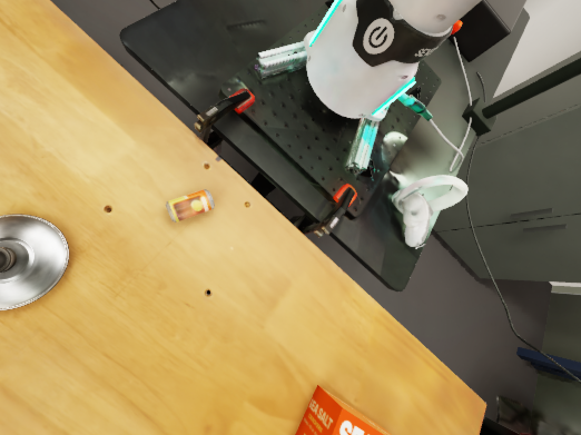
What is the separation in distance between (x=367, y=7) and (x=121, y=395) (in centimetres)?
50.8

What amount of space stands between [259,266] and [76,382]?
0.746ft

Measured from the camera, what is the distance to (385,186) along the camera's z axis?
46.4 centimetres

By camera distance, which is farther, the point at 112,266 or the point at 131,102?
the point at 131,102

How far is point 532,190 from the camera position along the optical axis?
108.6 centimetres

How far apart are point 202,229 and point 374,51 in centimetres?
31.1

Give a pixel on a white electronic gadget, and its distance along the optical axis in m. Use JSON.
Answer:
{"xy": [414, 215], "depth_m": 0.419}

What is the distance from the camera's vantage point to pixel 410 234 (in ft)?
1.44

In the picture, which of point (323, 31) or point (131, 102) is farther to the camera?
point (323, 31)

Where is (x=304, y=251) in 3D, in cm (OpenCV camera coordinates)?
(1.7, 5.1, 36.7)

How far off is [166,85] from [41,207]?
226 millimetres

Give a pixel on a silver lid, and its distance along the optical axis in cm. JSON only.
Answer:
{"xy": [9, 273], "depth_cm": 21.2}

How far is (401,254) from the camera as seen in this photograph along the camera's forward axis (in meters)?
0.45

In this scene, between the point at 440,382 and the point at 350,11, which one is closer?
the point at 350,11

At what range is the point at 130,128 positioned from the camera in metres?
0.29

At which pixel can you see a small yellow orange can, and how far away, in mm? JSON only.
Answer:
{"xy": [199, 206], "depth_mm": 289}

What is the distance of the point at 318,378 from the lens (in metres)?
0.34

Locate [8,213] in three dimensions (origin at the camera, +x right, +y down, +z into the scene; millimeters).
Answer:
(-303, -5, 231)

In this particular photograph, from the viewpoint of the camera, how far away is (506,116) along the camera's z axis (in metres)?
1.08

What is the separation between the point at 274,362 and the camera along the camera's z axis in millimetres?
320
